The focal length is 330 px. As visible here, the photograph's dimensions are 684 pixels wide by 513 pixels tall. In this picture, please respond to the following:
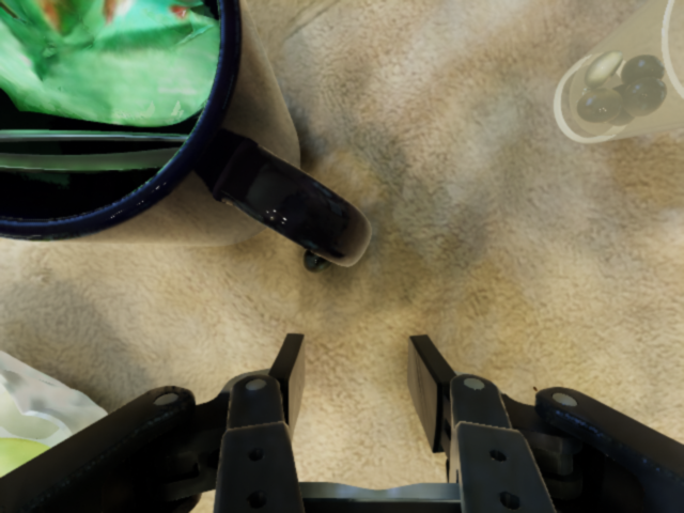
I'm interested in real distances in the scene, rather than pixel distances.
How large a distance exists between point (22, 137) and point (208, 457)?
0.280 feet

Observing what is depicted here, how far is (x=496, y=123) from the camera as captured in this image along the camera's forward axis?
156mm

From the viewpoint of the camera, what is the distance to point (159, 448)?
7.2 cm

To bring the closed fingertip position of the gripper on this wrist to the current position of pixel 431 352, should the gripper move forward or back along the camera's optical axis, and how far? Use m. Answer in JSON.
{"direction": "back", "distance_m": 0.020}

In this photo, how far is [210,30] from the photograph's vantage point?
68 millimetres

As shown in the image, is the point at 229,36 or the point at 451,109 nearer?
the point at 229,36

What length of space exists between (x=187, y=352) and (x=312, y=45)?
0.155 m

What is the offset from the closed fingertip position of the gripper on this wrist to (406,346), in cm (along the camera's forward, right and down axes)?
(2.8, 2.5, 0.4)

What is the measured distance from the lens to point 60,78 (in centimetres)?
7.7

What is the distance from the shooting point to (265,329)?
15.8 cm

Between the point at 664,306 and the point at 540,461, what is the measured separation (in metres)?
0.140

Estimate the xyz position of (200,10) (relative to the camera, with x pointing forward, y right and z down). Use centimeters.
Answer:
(7.5, -3.2, -5.6)

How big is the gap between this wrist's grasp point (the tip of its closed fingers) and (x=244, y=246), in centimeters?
7.5

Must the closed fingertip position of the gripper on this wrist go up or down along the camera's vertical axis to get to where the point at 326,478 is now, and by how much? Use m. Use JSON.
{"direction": "down", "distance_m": 0.068}

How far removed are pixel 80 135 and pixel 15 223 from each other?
3.3cm

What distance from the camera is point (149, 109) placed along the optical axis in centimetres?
9.0

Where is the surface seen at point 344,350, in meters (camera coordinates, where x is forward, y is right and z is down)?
(0.156, 0.001, 0.044)

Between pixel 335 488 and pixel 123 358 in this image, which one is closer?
pixel 335 488

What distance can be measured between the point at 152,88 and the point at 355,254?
0.225 ft

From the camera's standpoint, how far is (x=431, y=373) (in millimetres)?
97

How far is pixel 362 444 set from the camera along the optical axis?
0.161m

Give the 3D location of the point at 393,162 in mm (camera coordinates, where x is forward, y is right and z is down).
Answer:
(153, 24, -43)

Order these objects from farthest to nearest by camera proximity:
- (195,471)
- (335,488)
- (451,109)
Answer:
(451,109), (195,471), (335,488)

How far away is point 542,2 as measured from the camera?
154mm

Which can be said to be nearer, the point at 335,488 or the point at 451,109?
the point at 335,488

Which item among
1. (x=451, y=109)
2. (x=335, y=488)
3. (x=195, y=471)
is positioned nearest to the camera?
(x=335, y=488)

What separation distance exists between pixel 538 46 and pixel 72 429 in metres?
0.246
